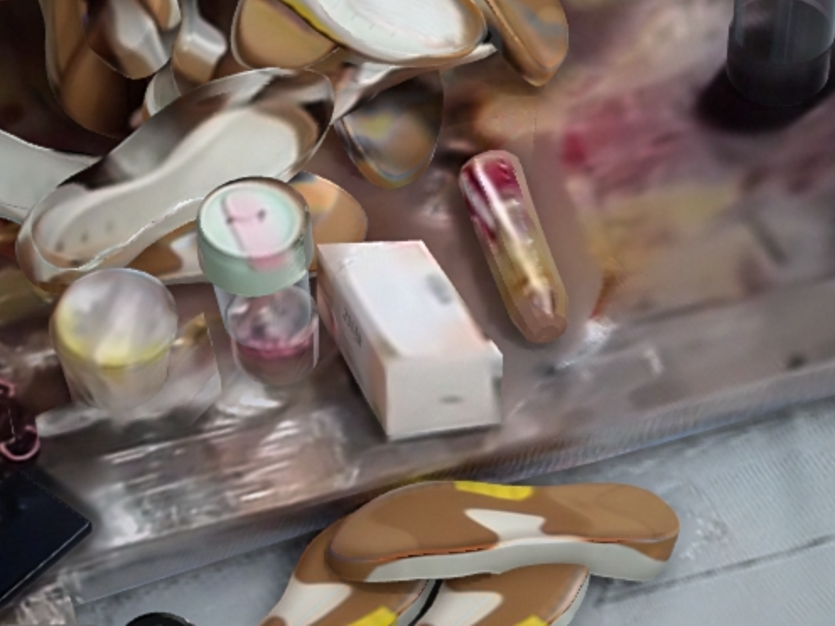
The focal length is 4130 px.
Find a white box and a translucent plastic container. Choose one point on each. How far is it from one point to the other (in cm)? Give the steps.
White box: at (410, 333), depth ~ 312.2 cm
Translucent plastic container: at (140, 404), depth ~ 313.5 cm
Gap across the image ~ 21.2 cm
Depth gap = 313.5 - 312.2 = 1.3 cm
Straight-line distance = sqrt(gap across the image**2 + depth gap**2) = sqrt(21.2**2 + 1.3**2) = 21.2 cm
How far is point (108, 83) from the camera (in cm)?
334.9
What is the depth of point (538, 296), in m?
3.20
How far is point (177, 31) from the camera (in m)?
3.31
